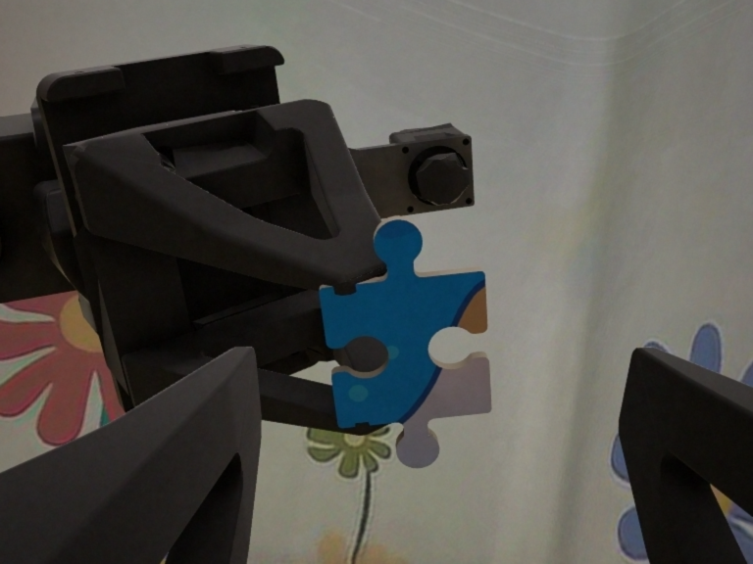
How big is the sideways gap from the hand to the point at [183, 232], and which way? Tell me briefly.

Something like 4.9 centimeters left.

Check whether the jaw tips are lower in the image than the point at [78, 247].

Yes.

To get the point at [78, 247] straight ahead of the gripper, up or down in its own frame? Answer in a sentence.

The gripper should go down.

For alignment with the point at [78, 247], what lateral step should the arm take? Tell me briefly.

Estimate: 8.8 centimeters left.

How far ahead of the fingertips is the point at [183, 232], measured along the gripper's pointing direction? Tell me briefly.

Looks like 5.8 centimeters.

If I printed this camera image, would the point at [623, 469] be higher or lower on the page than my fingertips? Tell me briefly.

The point at [623, 469] is lower in the camera image.

